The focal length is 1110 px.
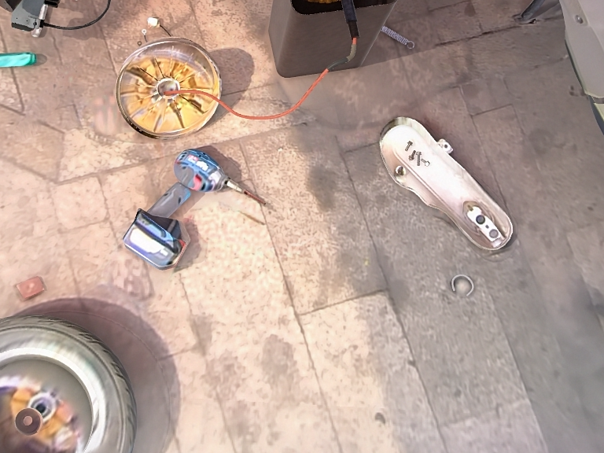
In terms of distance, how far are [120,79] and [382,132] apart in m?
0.561

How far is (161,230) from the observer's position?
219.0cm

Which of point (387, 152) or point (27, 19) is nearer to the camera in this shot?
point (27, 19)

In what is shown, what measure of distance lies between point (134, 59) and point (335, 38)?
0.405 m

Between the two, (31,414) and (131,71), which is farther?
(131,71)

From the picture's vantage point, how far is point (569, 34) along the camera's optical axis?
2138 millimetres

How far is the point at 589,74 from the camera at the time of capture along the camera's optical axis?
2132mm

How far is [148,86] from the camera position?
2257 mm

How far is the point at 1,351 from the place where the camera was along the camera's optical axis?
207.5cm

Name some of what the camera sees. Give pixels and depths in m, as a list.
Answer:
- blue cordless impact driver (147, 227): 2.186 m
- long shallow cover (442, 173): 2.367 m
- orange cable (321, 76): 2.049 m
- turquoise handled screwdriver (25, 60): 2.288 m
- white bolted insert (488, 232): 2.336 m

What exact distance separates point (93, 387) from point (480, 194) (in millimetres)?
903

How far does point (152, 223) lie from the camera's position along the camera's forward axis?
218.9 cm

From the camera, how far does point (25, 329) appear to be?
6.834 feet

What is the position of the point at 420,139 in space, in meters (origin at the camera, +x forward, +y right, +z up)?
(2.380, 0.254, 0.187)

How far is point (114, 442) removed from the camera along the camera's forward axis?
2054 mm

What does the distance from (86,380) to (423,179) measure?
0.818 meters

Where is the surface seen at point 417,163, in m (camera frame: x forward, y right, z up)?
(2.361, 0.246, 0.133)
